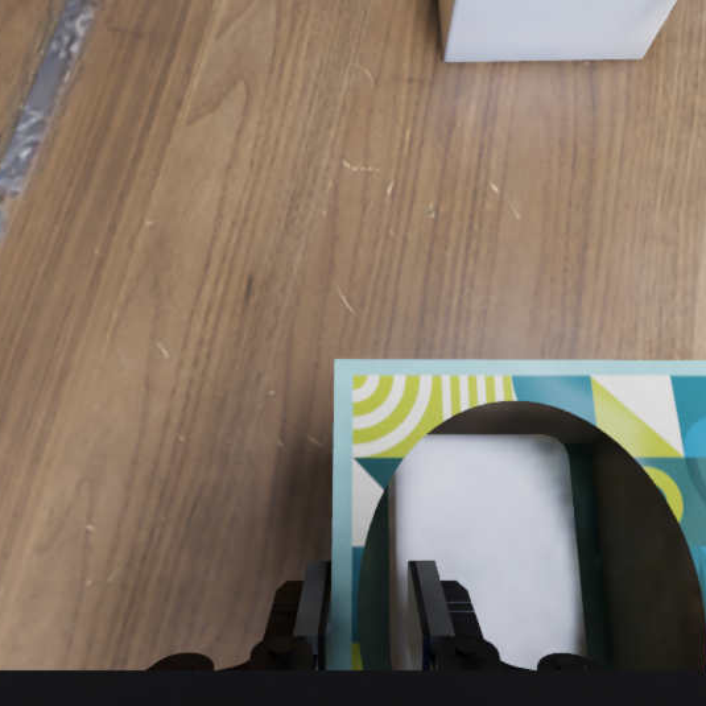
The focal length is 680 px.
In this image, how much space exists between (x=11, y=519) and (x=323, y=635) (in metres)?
0.215

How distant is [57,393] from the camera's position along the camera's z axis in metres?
0.315

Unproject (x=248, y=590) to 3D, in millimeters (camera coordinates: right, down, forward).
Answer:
(-44, 100, 293)

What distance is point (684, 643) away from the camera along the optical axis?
218 millimetres

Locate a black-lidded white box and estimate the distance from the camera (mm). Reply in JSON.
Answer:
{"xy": [487, 23], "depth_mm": 335}

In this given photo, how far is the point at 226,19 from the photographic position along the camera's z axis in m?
0.372

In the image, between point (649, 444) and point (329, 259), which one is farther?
point (329, 259)

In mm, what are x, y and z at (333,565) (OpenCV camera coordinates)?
(-5, 49, 160)

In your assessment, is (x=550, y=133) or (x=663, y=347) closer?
(x=663, y=347)

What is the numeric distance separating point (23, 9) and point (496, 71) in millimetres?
264

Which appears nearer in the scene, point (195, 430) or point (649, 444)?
point (649, 444)

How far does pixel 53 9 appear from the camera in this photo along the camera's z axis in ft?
1.225

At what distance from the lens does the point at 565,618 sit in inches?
8.37

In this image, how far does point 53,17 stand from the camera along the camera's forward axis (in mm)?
372

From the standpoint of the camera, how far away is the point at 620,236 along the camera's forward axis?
1.103 ft

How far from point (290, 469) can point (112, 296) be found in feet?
0.394

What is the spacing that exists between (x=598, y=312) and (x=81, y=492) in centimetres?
25.2

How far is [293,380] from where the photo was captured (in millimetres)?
317
